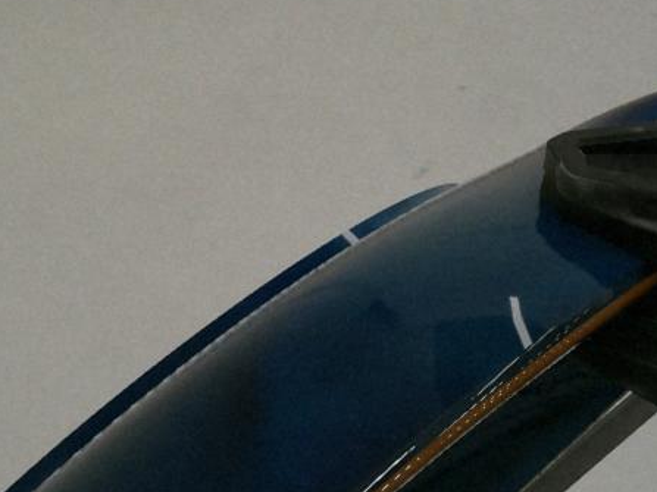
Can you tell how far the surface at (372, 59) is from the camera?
1030 millimetres.
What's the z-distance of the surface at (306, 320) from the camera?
377 millimetres.
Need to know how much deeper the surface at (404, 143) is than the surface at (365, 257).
607 millimetres.
